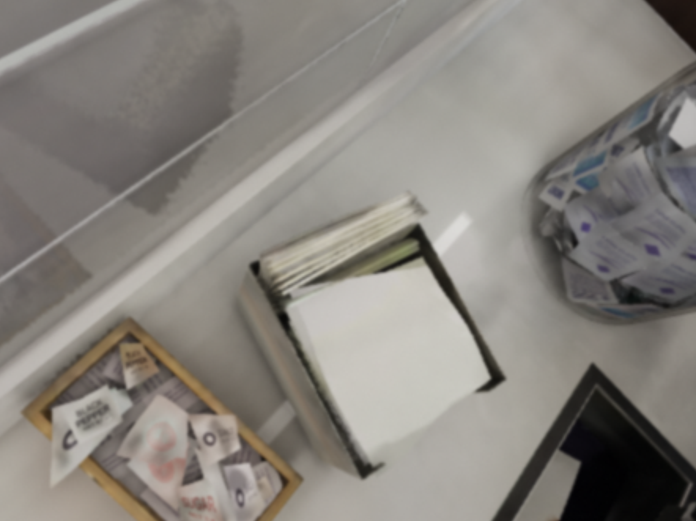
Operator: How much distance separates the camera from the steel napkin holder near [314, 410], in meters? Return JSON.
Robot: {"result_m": 0.331}
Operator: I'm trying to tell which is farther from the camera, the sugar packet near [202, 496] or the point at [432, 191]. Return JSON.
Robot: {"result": "point at [432, 191]"}
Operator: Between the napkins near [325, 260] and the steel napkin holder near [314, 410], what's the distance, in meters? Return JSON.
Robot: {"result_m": 0.110}
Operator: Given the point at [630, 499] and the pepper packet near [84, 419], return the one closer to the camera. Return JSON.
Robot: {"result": "pepper packet near [84, 419]"}
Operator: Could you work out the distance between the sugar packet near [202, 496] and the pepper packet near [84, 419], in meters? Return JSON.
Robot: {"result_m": 0.096}
